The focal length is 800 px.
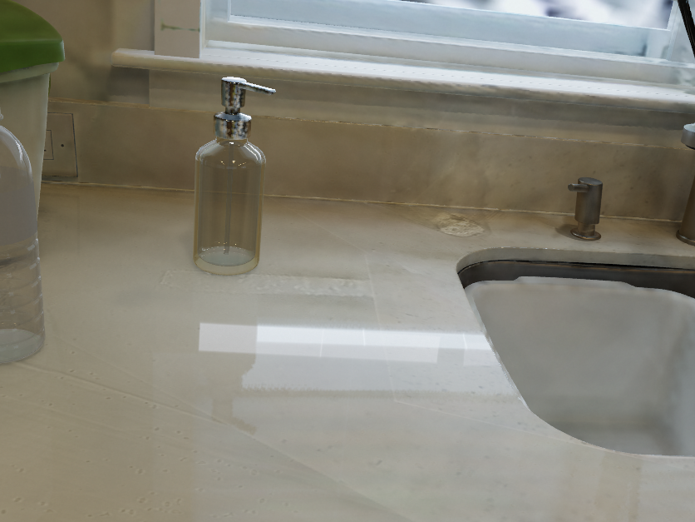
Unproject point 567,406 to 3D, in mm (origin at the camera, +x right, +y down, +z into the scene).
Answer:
(272, 180, 987)

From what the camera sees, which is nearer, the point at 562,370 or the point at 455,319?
the point at 455,319

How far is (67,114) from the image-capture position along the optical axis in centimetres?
96.8

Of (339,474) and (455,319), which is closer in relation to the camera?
(339,474)

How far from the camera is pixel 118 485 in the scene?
1.684ft

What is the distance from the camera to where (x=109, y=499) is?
0.501 meters

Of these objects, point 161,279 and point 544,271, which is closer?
point 161,279

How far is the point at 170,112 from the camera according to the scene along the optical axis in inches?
38.80

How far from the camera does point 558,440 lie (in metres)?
0.598

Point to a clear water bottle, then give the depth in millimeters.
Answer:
(7,320), 613 millimeters

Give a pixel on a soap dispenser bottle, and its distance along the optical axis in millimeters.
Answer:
(238, 163), 764 millimeters

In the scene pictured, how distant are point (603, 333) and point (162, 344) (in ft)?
1.807

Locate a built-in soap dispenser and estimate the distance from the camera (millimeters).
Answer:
(589,200), 986 millimeters

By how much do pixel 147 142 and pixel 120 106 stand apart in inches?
2.08

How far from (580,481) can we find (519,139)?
572 millimetres

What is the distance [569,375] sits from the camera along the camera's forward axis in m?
0.977

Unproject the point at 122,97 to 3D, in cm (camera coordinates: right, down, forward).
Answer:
(-27.5, -19.9, 99.1)

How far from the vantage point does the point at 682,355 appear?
3.155 feet

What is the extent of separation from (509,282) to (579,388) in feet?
0.548

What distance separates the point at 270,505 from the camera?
508mm
